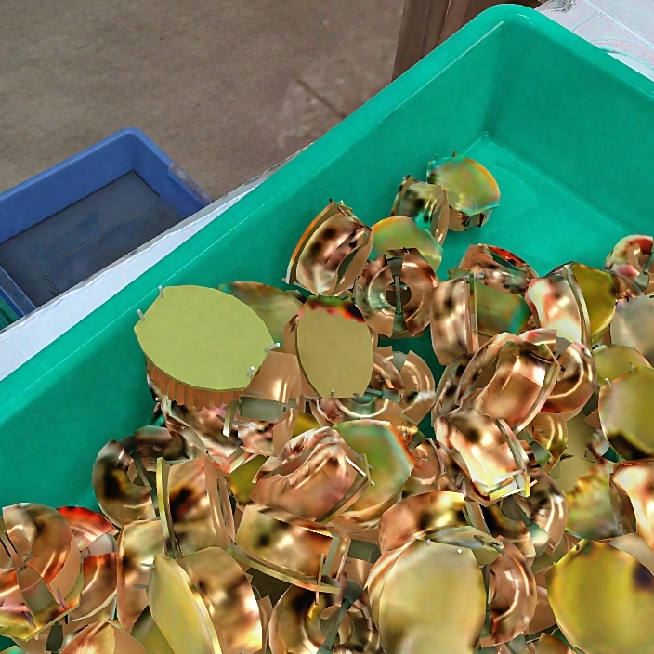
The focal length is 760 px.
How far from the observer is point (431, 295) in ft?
0.860

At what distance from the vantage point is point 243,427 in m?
0.207

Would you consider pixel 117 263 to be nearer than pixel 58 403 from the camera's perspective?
No

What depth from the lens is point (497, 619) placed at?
0.662 feet

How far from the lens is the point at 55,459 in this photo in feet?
0.739

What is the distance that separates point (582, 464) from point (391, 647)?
101 mm

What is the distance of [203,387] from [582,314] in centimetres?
14.3

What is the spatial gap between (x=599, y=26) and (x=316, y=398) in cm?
31.0

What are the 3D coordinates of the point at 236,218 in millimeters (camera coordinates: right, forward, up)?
(-29, 243, 35)

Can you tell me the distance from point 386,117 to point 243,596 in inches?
7.03

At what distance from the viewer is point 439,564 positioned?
0.194 meters

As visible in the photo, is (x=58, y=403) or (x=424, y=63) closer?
(x=58, y=403)

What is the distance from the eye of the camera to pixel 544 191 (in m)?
0.342

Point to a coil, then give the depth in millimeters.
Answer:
(217, 348), 191 millimeters

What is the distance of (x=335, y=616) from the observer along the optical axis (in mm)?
196

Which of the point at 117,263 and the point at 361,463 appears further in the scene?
the point at 117,263

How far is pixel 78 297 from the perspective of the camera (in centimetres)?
28.5

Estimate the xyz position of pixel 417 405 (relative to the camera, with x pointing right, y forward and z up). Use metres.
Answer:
(0.031, 0.261, -0.027)
